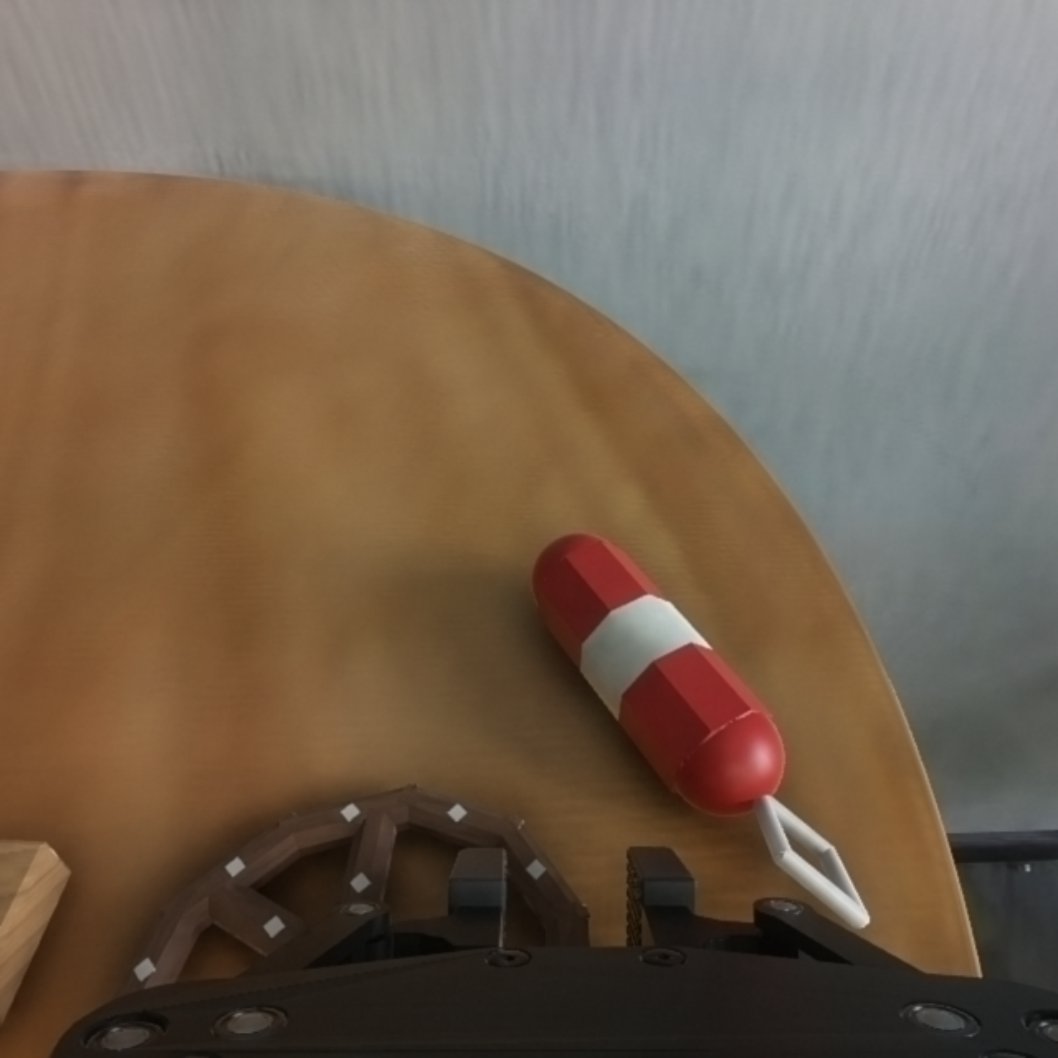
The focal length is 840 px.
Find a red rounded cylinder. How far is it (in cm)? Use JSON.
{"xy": [650, 691], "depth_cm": 15.7}
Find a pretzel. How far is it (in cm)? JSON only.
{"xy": [339, 825], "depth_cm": 15.1}
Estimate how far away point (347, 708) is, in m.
0.177
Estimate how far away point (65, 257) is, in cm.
32.3
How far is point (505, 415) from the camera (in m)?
0.250
